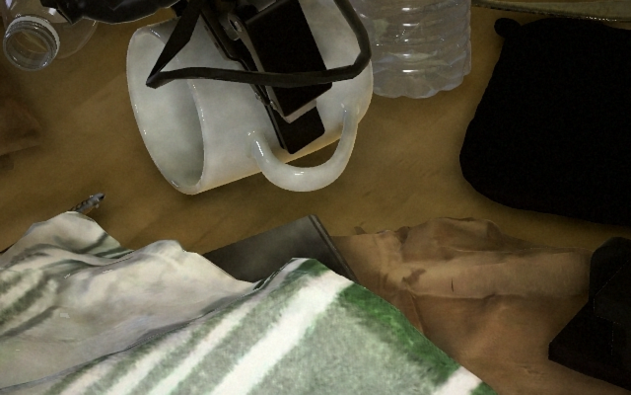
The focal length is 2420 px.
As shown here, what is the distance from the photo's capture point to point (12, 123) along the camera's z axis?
1.21 metres

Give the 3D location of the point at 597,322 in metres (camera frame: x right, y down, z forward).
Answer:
(0.122, 0.054, 1.046)

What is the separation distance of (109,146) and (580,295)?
0.846 feet

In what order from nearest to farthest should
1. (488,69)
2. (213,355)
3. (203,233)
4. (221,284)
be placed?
1. (213,355)
2. (221,284)
3. (203,233)
4. (488,69)

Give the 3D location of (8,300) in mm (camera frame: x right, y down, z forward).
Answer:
(-135, 45, 1065)

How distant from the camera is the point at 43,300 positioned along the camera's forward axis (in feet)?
3.51

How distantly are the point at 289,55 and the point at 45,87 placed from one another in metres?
0.22

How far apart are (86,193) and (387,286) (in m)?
0.17

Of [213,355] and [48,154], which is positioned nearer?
[213,355]

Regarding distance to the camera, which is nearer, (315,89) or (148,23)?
(315,89)

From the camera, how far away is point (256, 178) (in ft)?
3.83

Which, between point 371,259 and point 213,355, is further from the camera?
point 371,259

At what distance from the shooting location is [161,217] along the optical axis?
1.14m

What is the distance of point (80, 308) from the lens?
41.91 inches

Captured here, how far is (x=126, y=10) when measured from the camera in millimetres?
869

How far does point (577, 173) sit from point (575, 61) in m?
0.10

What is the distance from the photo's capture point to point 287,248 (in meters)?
1.08

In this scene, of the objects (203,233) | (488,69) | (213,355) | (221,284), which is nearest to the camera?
(213,355)

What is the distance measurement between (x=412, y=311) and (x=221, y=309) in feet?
0.32

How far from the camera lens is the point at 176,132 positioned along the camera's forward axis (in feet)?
3.87

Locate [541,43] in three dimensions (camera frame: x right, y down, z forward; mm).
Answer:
(116, -79, 1242)

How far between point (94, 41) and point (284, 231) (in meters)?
0.24

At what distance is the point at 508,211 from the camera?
1.14m
